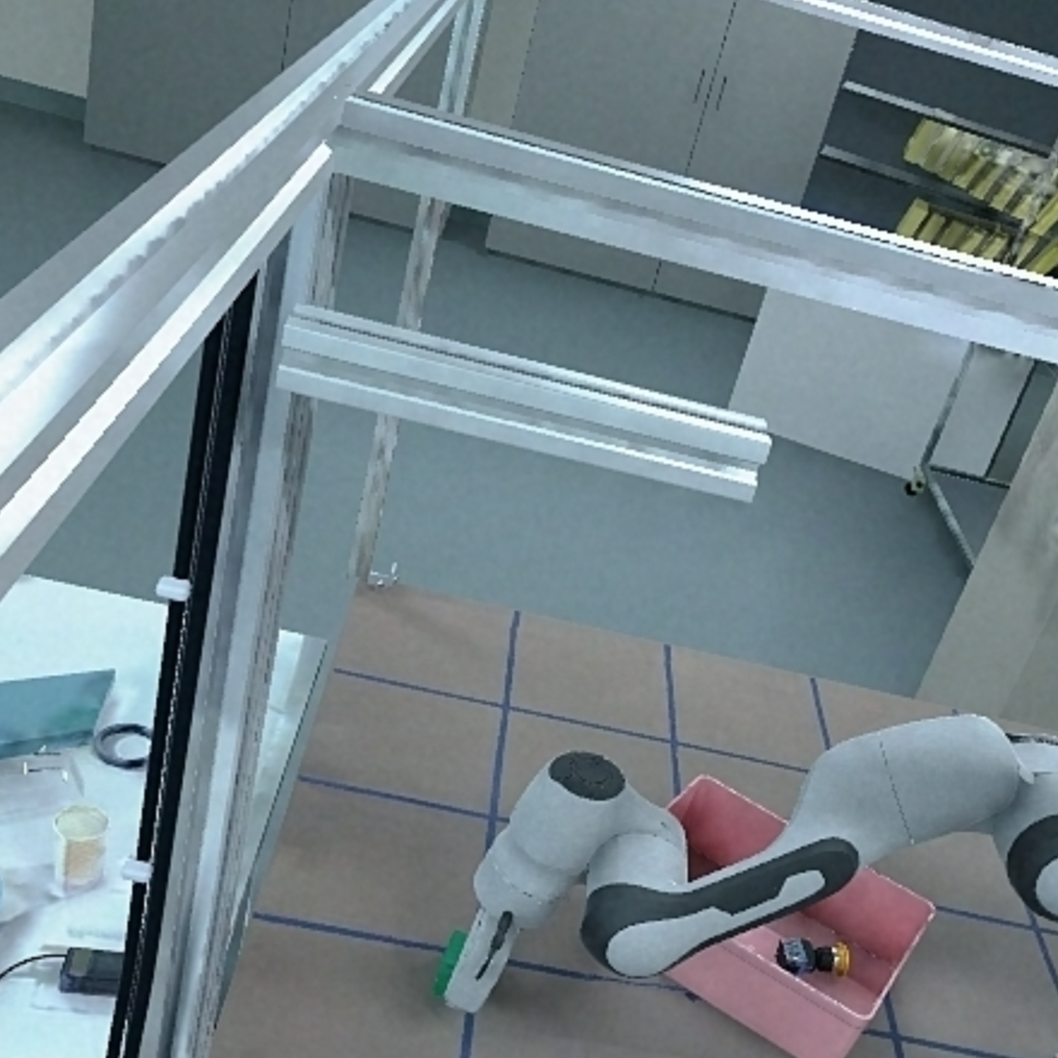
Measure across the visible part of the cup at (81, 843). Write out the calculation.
True size ≈ 9.3 cm
Endpoints: (81, 806), (81, 892)
Apparent size = 892 - 806 = 86 px
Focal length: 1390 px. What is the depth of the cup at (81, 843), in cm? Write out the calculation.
Distance from the camera = focal length × true size / apparent size = 1390 × 9.3 / 86 = 150.3 cm
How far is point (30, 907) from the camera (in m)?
1.494
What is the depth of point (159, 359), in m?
0.358
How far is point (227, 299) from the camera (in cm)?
41.7
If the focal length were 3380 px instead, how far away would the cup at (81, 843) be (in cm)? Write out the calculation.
Distance from the camera = focal length × true size / apparent size = 3380 × 9.3 / 86 = 365.5 cm
